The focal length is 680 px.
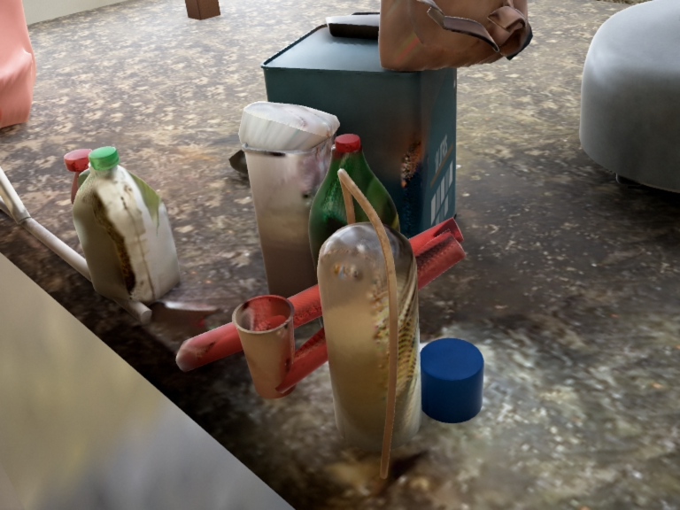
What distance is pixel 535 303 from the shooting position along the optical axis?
1004mm

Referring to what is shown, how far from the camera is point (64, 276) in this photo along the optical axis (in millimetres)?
1174

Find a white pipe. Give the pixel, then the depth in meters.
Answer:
(11,194), 1.324 meters

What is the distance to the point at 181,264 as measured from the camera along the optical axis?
3.860ft

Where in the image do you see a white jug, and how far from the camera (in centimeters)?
[121, 223], 98.1 centimeters

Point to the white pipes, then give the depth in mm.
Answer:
(55,244), 1235 mm

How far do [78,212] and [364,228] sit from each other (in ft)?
1.710

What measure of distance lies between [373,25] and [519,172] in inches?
19.35

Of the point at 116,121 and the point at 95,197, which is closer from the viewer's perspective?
the point at 95,197

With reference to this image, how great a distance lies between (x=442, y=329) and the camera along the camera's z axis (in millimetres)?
969

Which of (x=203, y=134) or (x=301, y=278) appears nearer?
(x=301, y=278)

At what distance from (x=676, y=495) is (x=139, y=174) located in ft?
3.964

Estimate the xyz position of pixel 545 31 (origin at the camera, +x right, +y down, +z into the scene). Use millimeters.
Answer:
(665, -723, 2193)

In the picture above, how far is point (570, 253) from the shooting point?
1.107 metres

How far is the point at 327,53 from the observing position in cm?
101.5

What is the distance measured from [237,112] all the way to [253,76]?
0.991 feet

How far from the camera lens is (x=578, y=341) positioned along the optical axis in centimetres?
92.5

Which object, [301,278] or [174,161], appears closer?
[301,278]

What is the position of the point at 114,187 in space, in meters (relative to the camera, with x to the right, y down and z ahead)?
(-0.328, -0.099, 0.988)

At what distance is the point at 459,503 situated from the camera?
2.375 feet
